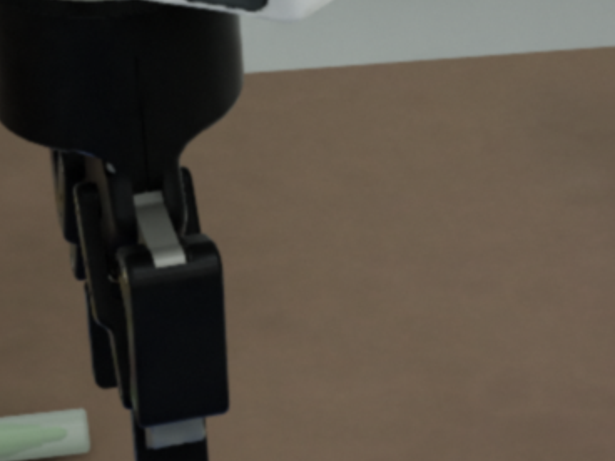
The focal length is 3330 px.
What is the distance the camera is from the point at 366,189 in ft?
4.47

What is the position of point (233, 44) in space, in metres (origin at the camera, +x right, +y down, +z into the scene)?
(-0.022, -0.054, 0.963)

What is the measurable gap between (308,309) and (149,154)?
0.34 meters

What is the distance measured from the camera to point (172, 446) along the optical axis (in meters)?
1.00

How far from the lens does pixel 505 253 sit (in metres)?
1.32

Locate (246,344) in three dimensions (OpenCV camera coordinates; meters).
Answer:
(-0.023, 0.044, 1.268)

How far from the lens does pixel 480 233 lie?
133.1cm

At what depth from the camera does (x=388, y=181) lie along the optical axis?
1366mm

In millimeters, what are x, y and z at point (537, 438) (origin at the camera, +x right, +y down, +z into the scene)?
(84, 76, 1213)

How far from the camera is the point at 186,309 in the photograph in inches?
37.21

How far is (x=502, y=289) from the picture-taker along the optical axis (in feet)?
4.25

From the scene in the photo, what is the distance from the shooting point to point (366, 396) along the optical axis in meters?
1.24

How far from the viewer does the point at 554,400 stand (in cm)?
123.3
